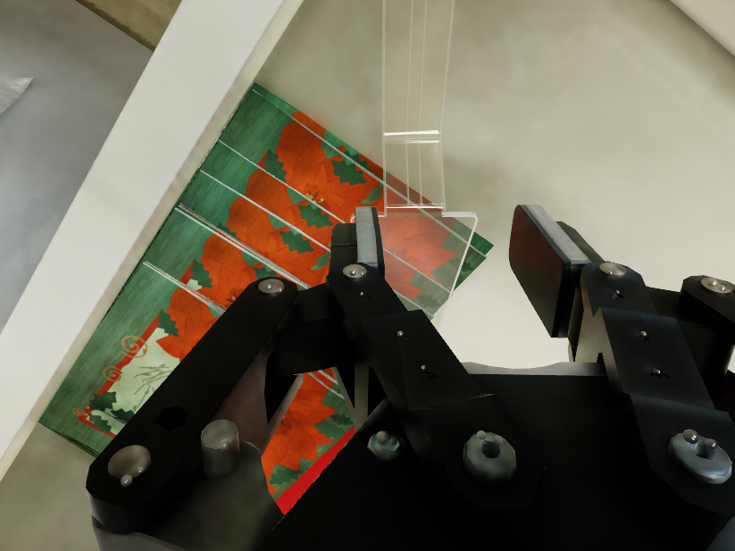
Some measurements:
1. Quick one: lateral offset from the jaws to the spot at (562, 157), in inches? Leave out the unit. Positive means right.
2.4
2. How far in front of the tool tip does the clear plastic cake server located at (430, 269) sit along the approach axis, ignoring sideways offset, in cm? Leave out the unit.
4.8
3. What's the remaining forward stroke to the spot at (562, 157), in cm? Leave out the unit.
6.4
